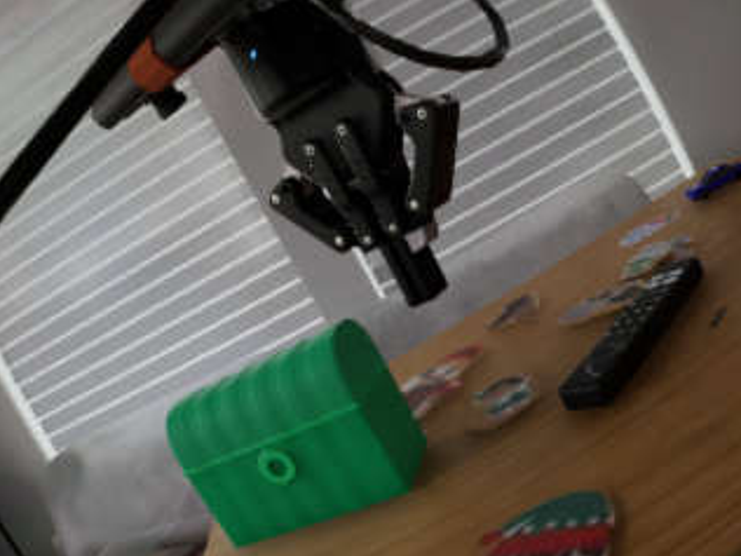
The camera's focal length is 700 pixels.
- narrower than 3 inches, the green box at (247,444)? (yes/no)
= no
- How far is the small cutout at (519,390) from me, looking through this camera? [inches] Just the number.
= 16
